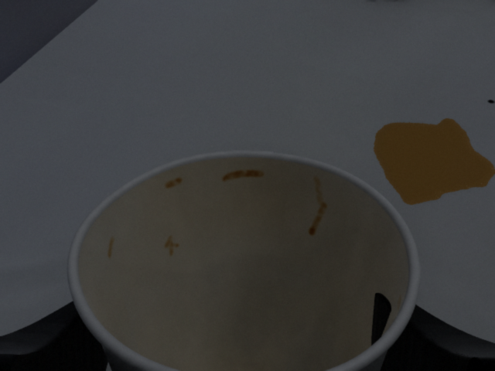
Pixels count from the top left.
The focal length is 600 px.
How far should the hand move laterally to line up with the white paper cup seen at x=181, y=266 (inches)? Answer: About 0.8in to the left, I think.
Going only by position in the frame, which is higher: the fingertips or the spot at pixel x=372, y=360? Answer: In the frame, the fingertips appear higher than the spot at pixel x=372, y=360.
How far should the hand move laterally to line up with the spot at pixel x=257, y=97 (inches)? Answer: About 0.3in to the right, I think.
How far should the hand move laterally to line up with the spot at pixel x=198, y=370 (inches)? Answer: About 0.7in to the left, I think.
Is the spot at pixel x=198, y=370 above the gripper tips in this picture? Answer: No.
